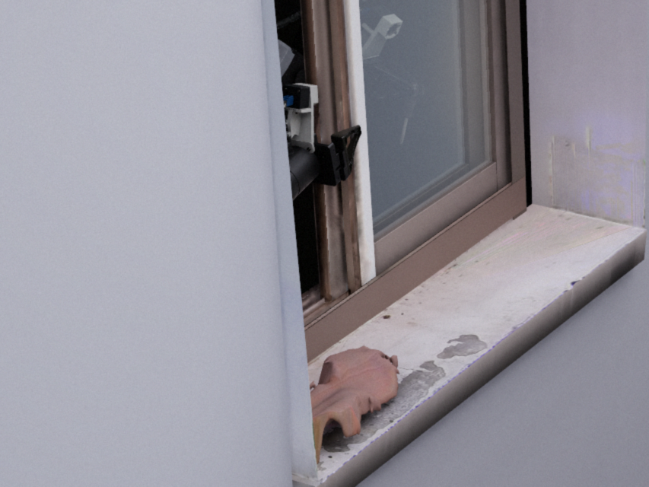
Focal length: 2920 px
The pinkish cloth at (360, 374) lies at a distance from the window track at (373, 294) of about 27 cm.
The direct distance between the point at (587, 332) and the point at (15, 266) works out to 144 cm.
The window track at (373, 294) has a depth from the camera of 417 cm.
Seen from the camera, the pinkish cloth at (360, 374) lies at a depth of 392 cm.
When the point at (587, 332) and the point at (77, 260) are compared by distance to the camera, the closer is the point at (77, 260).
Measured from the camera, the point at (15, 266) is 316 cm away.
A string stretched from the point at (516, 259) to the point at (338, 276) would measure 34 cm.
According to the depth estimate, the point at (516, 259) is 436 cm from the camera.
